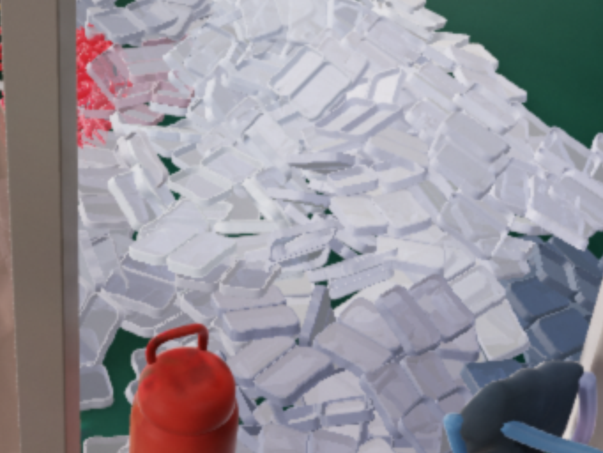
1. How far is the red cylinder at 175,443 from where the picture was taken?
Around 90.1 cm.
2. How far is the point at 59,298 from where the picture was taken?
Around 81.0 cm.
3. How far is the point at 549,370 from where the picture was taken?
Around 69.4 cm.
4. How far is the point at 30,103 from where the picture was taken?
Around 72.8 cm.
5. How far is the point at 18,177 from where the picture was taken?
Around 76.1 cm.
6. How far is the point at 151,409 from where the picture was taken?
Around 89.7 cm.
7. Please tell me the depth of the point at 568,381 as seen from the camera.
Around 69.6 cm.
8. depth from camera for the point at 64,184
Around 76.4 cm.
